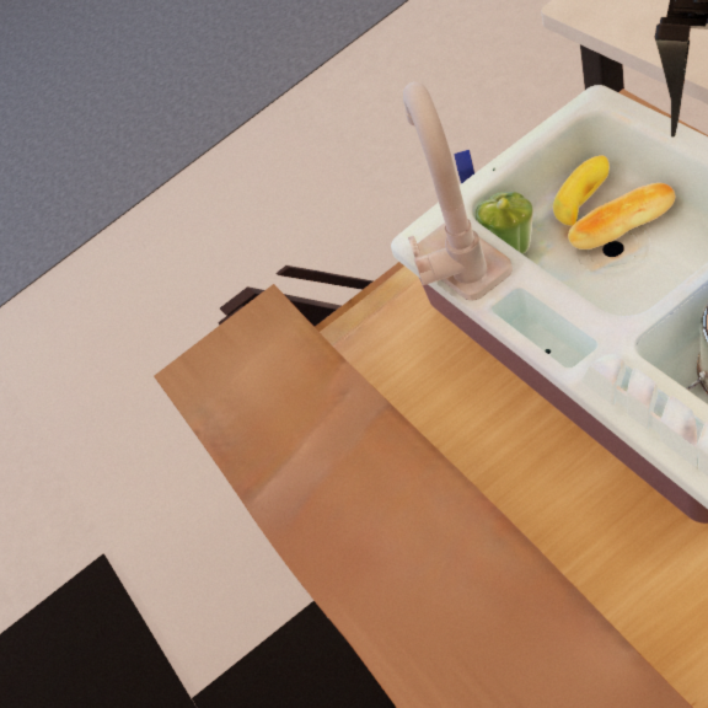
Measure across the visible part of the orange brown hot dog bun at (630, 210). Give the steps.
Actual size ≈ 9.9 cm
Opposite edges: (569, 242), (673, 189)
Size in pixels = √((673 − 569)² + (242 − 189)²) = 117 px
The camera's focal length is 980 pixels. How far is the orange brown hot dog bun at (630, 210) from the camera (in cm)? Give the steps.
Distance from the camera = focal length × actual size ÷ size in pixels = 980 × 9.9 ÷ 117 = 82.9 cm
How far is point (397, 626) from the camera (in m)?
0.71
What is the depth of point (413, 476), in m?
0.77
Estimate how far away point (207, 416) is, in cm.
88.1
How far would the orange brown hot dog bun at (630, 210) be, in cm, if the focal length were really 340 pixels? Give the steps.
Distance from the camera = focal length × actual size ÷ size in pixels = 340 × 9.9 ÷ 117 = 28.8 cm
